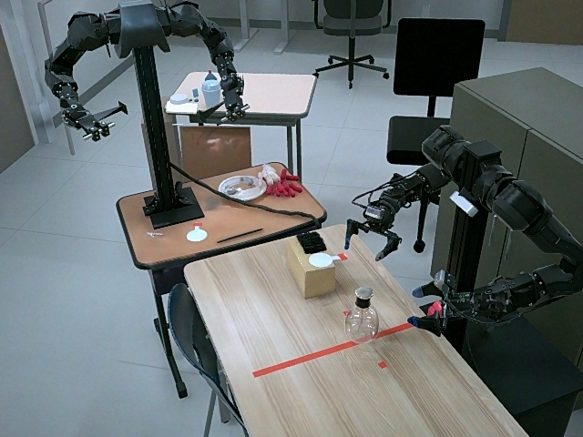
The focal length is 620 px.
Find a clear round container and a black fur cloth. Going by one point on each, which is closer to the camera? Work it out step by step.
Clear round container: pixel (366, 329), depth ~ 167.0 cm
Black fur cloth: pixel (310, 245), depth ~ 191.5 cm
Comparison: 167.0 < 191.5
Answer: clear round container
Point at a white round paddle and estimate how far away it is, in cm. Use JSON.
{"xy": [321, 258], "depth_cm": 186.8}
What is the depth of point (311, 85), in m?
3.126
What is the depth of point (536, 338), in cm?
201.9
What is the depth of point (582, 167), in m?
1.909
